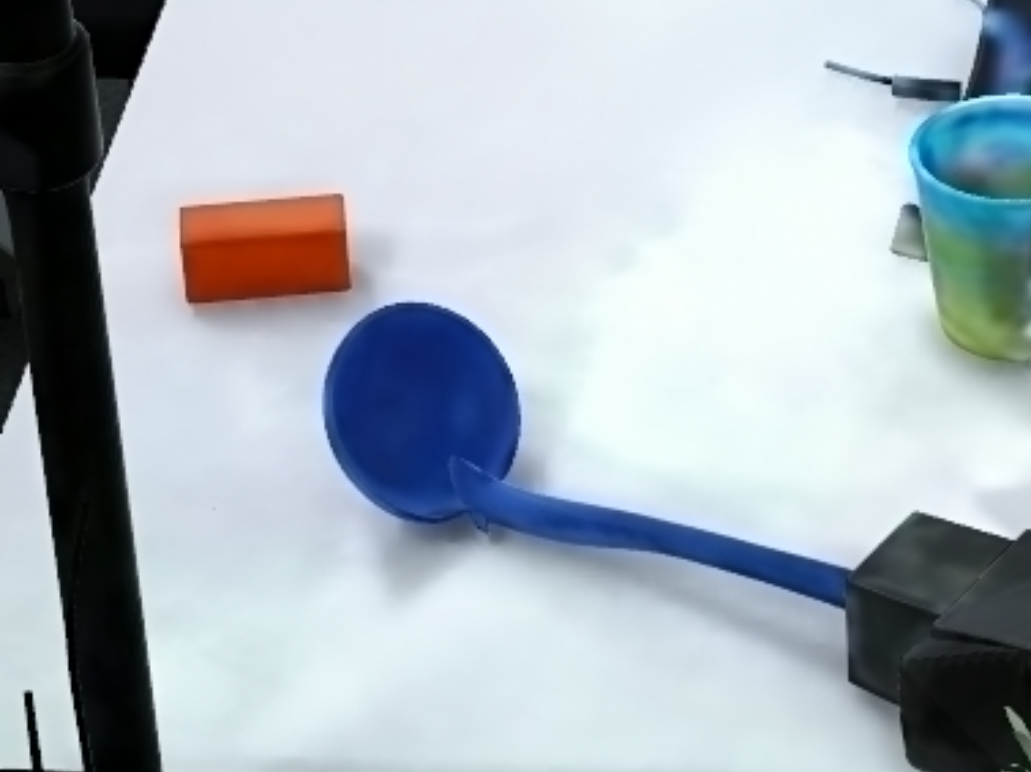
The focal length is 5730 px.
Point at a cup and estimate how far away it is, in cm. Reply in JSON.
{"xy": [1018, 233], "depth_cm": 202.7}
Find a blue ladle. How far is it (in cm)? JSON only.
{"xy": [448, 394], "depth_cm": 201.2}
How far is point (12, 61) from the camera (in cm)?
165.3
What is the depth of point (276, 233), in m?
2.092
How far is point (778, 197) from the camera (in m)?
2.159
